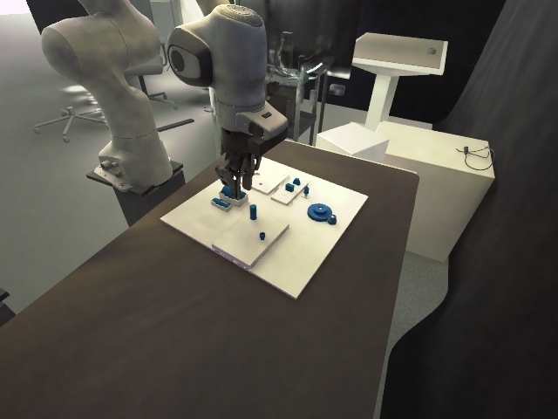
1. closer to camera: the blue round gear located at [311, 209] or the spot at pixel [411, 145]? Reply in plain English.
Of the blue round gear located at [311, 209] and the spot at pixel [411, 145], nearest the camera position is the blue round gear located at [311, 209].
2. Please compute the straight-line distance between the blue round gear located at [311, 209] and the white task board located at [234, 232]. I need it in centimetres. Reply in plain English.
distance from the blue round gear located at [311, 209] to the white task board located at [234, 232] is roughly 20.1 centimeters
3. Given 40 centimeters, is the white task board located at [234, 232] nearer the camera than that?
no
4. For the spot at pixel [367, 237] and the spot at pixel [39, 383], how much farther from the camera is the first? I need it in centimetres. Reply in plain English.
How much farther the spot at pixel [367, 237] is than the spot at pixel [39, 383] from the camera: 25.3 centimeters.
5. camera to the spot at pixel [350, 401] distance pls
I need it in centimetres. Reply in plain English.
The z-distance from the camera to the spot at pixel [350, 401] is 42.7 centimeters.
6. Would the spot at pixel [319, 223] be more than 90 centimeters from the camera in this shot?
no
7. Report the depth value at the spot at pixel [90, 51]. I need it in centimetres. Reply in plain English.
Measured from the camera, the spot at pixel [90, 51] is 56.0 centimeters away.
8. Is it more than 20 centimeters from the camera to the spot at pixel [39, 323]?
yes
